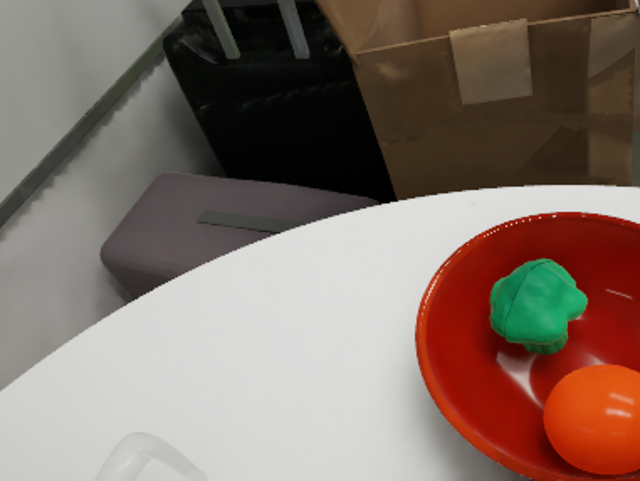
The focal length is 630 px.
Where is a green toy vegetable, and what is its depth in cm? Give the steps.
Location: (536, 285)
Edges: (513, 343), (557, 265)
Apparent span = sqrt((557 - 513)^2 + (343 - 265)^2) = 90 px
Real span ≈ 5.0 cm
Depth = focal length * real span / apparent span = 630 * 5.0 / 90 = 35.0 cm
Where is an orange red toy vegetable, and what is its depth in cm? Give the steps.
Location: (587, 412)
Edges: (608, 365), (608, 473)
Apparent span = 473 - 365 = 108 px
Real span ≈ 4.8 cm
Depth = focal length * real span / apparent span = 630 * 4.8 / 108 = 28.0 cm
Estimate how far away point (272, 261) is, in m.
0.482
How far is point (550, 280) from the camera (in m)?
0.338
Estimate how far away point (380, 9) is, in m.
0.665
